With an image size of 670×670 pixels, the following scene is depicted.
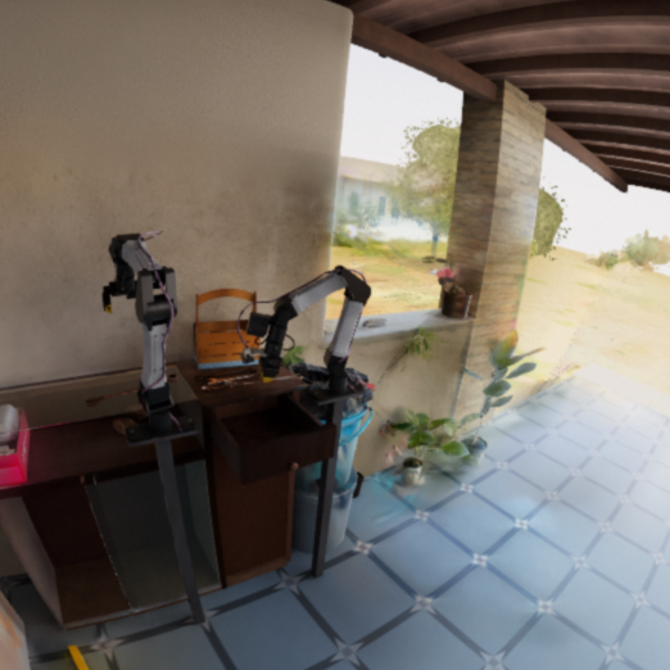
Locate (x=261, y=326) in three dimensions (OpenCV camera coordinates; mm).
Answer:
(-231, -26, 1246)

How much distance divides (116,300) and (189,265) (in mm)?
316

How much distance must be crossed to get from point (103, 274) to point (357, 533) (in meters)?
1.807

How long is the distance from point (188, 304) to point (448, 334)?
169.2 centimetres

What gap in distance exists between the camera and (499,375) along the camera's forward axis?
2.606m

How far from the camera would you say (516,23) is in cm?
134.5

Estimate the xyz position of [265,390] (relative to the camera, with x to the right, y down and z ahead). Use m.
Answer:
(-0.242, 0.193, 1.370)

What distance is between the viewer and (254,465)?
1112 millimetres

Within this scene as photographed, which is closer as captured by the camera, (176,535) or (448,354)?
(176,535)

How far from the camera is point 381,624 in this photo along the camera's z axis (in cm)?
147.7

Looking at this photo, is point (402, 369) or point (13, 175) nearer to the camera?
point (13, 175)

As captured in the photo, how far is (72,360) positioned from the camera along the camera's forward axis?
51.13 inches

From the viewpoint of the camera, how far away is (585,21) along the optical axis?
1.105 metres

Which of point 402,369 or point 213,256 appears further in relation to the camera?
point 402,369

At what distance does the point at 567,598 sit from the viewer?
1545 millimetres

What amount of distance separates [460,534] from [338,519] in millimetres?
795

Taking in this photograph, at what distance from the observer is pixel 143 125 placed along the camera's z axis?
1190 mm
